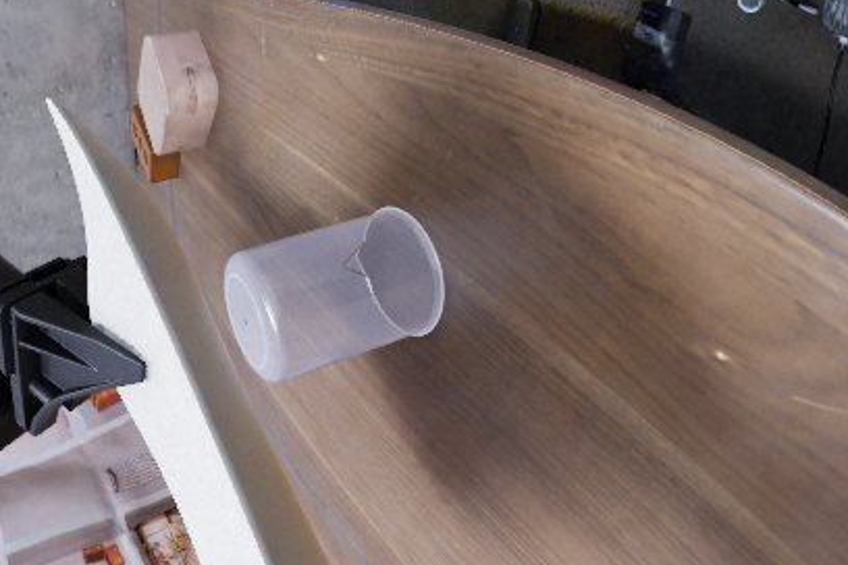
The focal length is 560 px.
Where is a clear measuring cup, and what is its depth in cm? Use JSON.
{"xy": [283, 300], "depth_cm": 24.6}
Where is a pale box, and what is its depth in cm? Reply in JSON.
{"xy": [169, 71], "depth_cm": 45.0}
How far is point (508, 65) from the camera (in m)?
0.205
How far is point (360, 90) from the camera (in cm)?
29.5
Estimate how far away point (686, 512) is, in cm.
19.1
